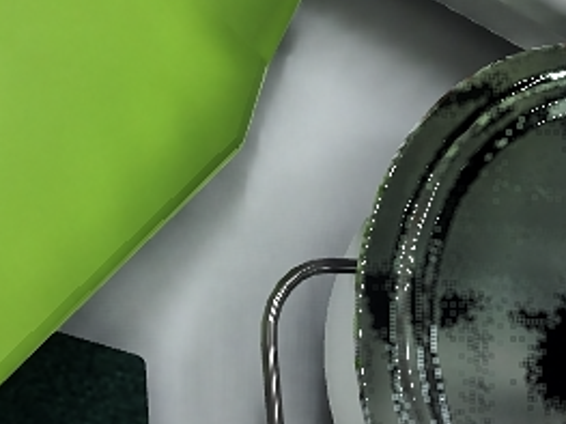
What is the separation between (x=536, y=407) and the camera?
10.0 centimetres

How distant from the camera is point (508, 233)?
0.11m

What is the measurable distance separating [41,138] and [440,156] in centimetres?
5.7

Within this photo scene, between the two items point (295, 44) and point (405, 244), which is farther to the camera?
point (295, 44)

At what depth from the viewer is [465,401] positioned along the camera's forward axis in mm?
96

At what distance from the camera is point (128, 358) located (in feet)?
0.38

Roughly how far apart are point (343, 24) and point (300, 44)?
0.01m

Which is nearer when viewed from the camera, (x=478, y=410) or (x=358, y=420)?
(x=478, y=410)

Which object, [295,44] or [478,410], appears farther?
[295,44]

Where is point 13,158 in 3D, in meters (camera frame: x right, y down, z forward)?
(-0.038, -0.008, 0.093)

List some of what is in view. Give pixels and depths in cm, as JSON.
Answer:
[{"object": "green toy", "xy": [33, 138], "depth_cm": 9.5}]

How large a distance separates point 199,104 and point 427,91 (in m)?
0.06

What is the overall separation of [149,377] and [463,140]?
0.220 feet

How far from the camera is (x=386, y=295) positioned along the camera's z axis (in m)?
0.09

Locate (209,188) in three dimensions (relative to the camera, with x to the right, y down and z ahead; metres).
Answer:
(-0.015, -0.005, 0.137)

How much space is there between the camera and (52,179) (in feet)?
0.31

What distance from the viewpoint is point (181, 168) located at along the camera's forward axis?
111 millimetres

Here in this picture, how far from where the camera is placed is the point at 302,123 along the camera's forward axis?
148 millimetres
